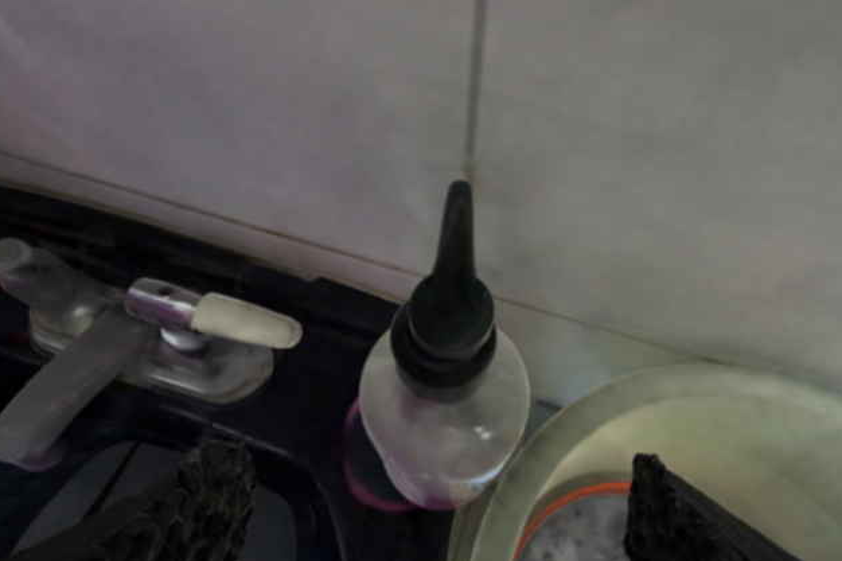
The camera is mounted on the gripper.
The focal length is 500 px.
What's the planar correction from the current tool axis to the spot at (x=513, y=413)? Aligning the claw with the spot at (x=513, y=413) in the tool frame takes 0.9 inches right and 1.5 inches down.
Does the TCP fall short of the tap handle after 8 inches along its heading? No
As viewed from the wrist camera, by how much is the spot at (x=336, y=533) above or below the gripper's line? A correction of 6.5 inches down.
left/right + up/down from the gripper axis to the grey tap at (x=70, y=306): The sideways and vertical offset from the gripper's axis to the grey tap at (x=70, y=306) is 8.9 inches left and 2.3 inches down.
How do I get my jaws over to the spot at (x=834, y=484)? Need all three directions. The spot at (x=834, y=484) is 7.8 inches right, 5.0 inches down and 4.8 inches forward.
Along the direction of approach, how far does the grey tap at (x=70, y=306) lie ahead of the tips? 7.5 inches more.
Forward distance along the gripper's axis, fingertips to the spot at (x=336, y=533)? Looks like 4.8 inches.
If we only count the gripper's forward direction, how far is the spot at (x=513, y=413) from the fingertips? 2.6 inches.
